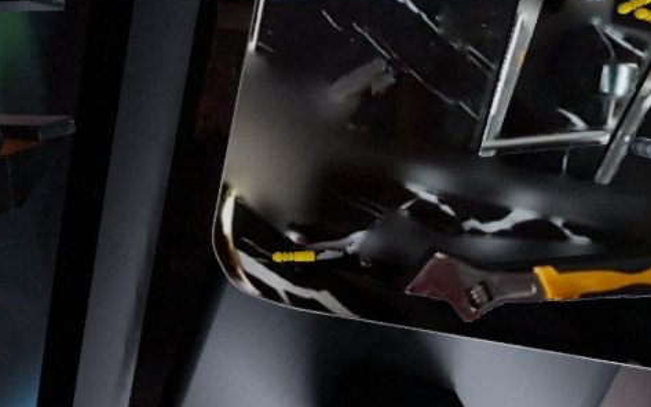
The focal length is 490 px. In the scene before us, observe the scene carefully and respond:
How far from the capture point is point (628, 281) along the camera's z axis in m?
0.30

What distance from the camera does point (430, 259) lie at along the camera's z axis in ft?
0.92

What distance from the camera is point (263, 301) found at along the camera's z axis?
0.63 metres

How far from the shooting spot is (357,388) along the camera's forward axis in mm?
634

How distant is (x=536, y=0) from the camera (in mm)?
244

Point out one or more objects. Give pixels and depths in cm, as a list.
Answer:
- adjustable wrench [435,272]: 27.7 cm

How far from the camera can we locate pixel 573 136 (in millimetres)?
271

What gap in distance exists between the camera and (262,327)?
2.115 ft

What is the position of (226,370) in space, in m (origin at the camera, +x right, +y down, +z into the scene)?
(-0.139, 0.213, 0.657)

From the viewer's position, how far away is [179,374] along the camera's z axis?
661 mm
